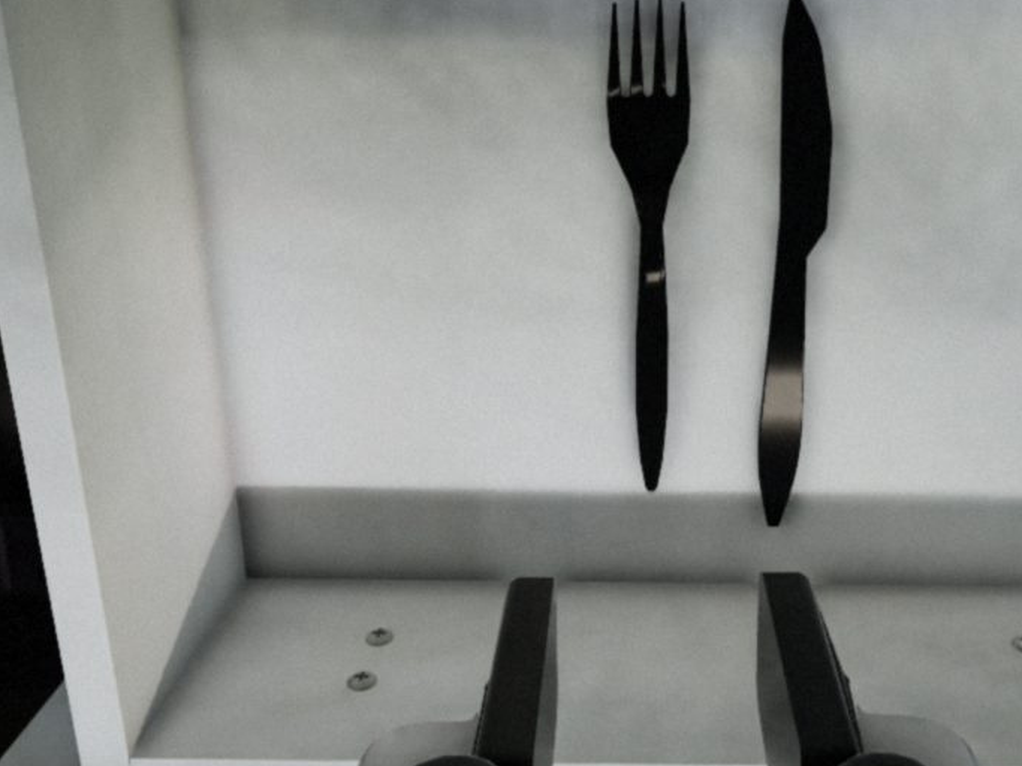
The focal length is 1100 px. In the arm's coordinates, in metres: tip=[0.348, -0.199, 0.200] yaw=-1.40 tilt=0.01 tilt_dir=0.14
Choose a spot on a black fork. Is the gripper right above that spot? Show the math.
Black fork: pixel (662, 121)
Where the gripper would land: (652, 286)
Offset right in the image ≈ 0.002 m
Offset up in the image ≈ 0.046 m
Image right, in the arm's axes = (cos(yaw), sin(yaw)) = (cos(-1.40), sin(-1.40)) = (0.170, -0.985)
Image up, in the arm's axes = (-sin(yaw), cos(yaw)) = (0.985, 0.170)
Move = offset right × image right + offset up × image up = 0.002 × (0.170, -0.985) + 0.046 × (0.985, 0.170) = (0.046, 0.006) m
Target = tip + move = (0.348, -0.199) + (0.046, 0.006) = (0.394, -0.193) m
Distance to move = √(0.046² + 0.006²) = 0.046 m
Lined up (within 0.02 m)? 0.046 ≥ 0.02, so no
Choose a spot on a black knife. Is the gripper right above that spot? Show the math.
Black knife: pixel (807, 178)
Where the gripper would land: (652, 286)
Offset right in the image ≈ 0.044 m
Offset up in the image ≈ 0.030 m
Image right, in the arm's axes = (cos(yaw), sin(yaw)) = (cos(-1.40), sin(-1.40)) = (0.170, -0.985)
Image up, in the arm's axes = (-sin(yaw), cos(yaw)) = (0.985, 0.170)
Move = offset right × image right + offset up × image up = 0.044 × (0.170, -0.985) + 0.030 × (0.985, 0.170) = (0.037, -0.038) m
Target = tip + move = (0.348, -0.199) + (0.037, -0.038) = (0.385, -0.237) m
Distance to move = √(0.037² + (-0.038)²) = 0.053 m
Lined up (within 0.02 m)? 0.053 ≥ 0.02, so no
